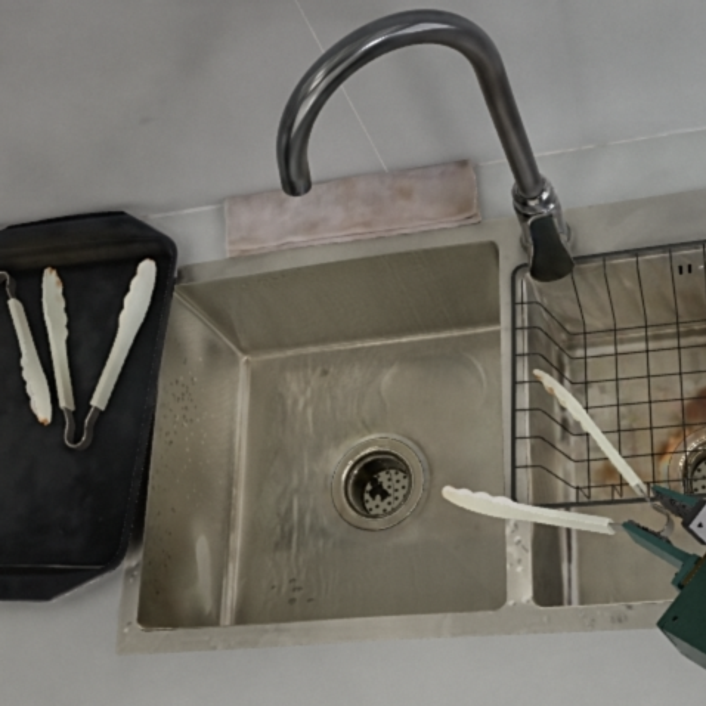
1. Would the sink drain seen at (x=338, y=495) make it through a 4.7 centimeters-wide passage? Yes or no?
No
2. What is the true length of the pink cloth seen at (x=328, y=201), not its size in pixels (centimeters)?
About 27.7 centimeters
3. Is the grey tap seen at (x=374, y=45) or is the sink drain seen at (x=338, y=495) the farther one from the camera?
The sink drain
